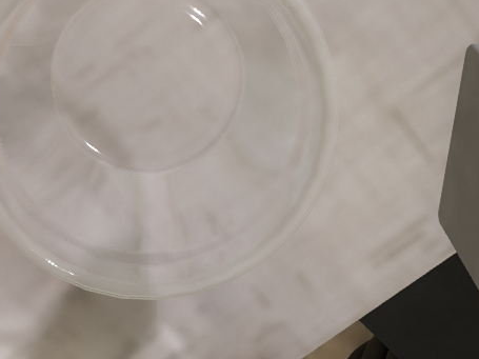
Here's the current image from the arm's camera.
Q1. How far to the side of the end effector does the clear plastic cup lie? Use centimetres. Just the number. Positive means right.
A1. -0.6

